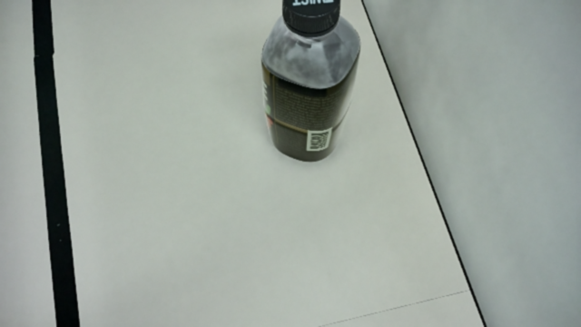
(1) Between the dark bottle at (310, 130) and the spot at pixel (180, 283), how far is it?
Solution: 6.2 inches
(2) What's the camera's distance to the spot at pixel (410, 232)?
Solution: 20.0 inches
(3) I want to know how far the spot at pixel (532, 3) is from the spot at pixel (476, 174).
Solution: 5.8 inches
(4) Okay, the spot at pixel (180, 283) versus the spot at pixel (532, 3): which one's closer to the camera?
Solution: the spot at pixel (532, 3)
